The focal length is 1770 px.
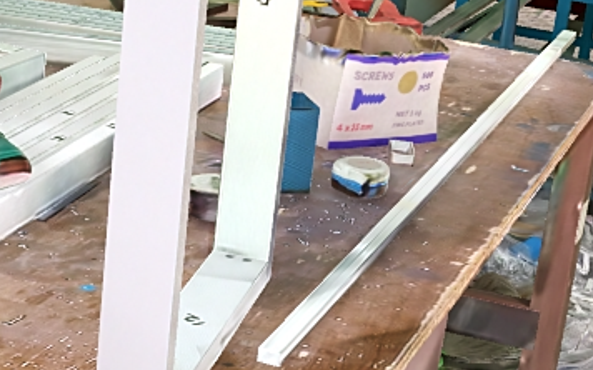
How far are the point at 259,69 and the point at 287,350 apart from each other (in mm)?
245

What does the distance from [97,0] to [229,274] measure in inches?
43.23

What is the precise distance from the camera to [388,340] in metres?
1.460

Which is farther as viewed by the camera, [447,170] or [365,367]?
[447,170]

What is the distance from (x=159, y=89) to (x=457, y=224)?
2.197 ft

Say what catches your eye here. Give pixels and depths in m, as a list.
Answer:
- tape measure (358, 180): 1.792 m

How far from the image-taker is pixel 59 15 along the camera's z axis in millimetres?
2225

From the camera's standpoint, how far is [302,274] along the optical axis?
5.188 ft

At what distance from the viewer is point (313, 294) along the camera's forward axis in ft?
4.943

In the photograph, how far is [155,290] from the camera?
3.917 ft

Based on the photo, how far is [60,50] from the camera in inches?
84.29

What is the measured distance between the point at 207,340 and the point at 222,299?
0.087m

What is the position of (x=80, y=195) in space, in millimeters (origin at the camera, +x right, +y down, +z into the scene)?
(-208, 10, 1703)

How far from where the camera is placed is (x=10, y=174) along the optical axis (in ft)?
5.093

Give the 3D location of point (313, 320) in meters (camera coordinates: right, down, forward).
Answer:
(0.014, 0.112, 1.459)

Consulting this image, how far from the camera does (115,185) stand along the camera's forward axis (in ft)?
3.862

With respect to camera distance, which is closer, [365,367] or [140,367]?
[140,367]
